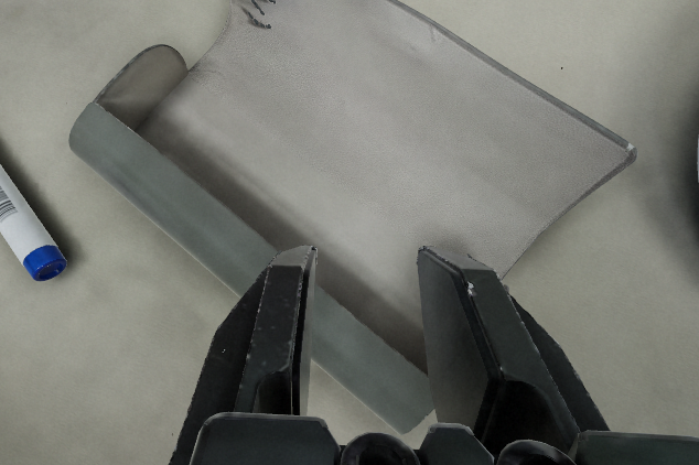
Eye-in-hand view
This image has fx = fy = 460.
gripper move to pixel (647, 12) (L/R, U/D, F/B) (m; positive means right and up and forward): [0.123, 0.046, 0.132]
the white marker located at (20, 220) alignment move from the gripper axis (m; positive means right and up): [-0.123, -0.019]
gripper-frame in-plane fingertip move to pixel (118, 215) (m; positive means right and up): [-0.092, -0.023]
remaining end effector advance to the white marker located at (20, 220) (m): 0.047
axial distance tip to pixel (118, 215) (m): 0.062
